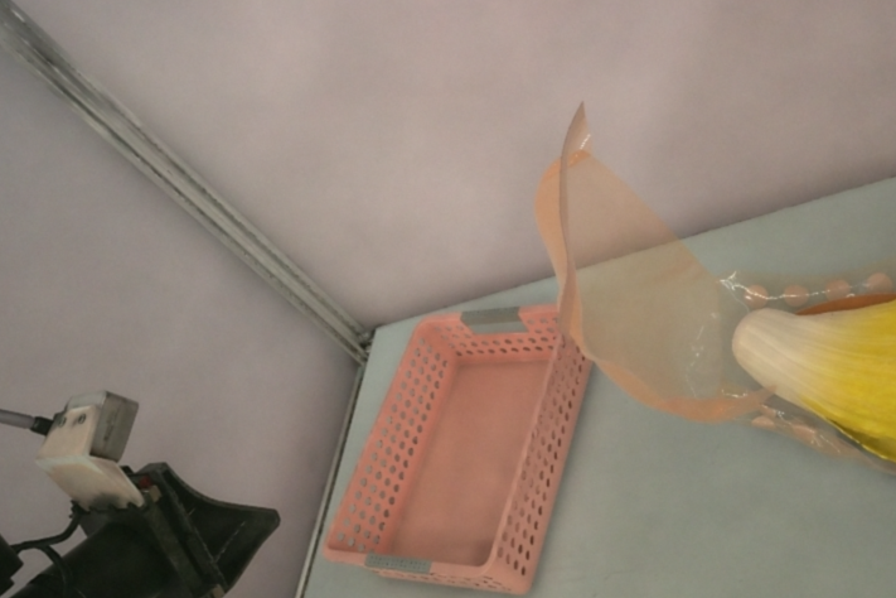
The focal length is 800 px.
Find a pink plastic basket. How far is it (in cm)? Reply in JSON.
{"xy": [485, 438], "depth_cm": 89.5}
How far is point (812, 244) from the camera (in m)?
0.848
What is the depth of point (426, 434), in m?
0.929
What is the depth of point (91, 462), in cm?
47.0
